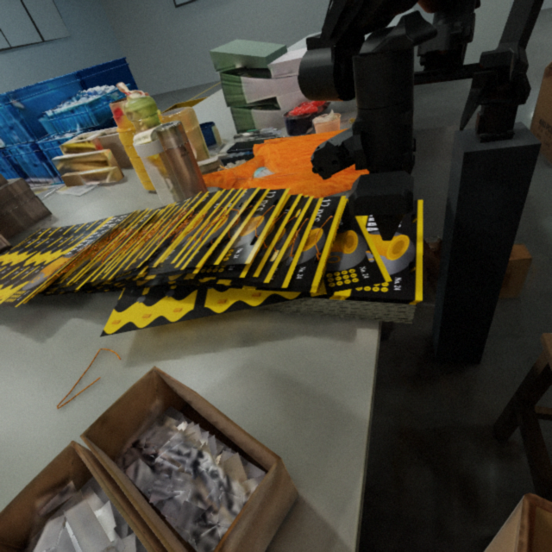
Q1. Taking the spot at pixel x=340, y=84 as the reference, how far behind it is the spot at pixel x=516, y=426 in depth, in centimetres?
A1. 53.9

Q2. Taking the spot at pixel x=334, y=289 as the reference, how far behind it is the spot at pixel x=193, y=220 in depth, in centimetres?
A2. 15.2

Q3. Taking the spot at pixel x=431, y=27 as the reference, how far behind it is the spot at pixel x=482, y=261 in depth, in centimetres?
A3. 59.3

